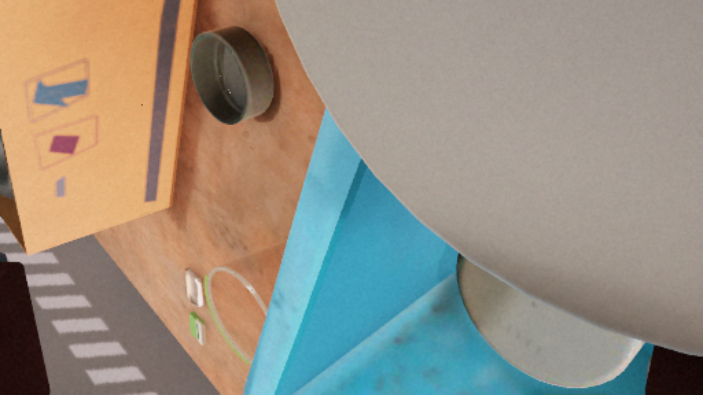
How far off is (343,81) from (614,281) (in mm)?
46

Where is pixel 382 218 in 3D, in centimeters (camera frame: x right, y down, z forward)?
(1.2, 0.8, 23.5)

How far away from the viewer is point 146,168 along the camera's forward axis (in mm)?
792

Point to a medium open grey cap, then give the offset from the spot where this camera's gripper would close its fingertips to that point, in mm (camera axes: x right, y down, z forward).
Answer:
(225, 91), offset (-136, -135, 574)

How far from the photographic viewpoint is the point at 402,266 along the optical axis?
304 mm

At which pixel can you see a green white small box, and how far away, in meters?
[198,332], 0.989 meters

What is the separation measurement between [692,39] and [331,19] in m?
0.05

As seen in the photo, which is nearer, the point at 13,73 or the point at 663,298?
the point at 663,298

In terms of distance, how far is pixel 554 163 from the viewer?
2.81 inches

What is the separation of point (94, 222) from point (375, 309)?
1.950 feet

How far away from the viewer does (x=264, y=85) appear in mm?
598

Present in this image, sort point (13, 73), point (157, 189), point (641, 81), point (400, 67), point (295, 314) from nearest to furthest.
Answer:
point (641, 81) < point (400, 67) < point (295, 314) < point (13, 73) < point (157, 189)

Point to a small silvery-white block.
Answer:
(197,298)

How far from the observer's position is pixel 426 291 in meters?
0.39

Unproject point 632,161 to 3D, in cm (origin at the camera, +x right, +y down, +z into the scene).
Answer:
(3.0, -0.4, 6.4)

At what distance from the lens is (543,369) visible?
30.8 centimetres

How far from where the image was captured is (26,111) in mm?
606

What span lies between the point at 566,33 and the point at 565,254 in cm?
2.7

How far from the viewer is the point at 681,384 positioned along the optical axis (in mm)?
84

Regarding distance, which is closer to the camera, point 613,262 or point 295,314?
point 613,262
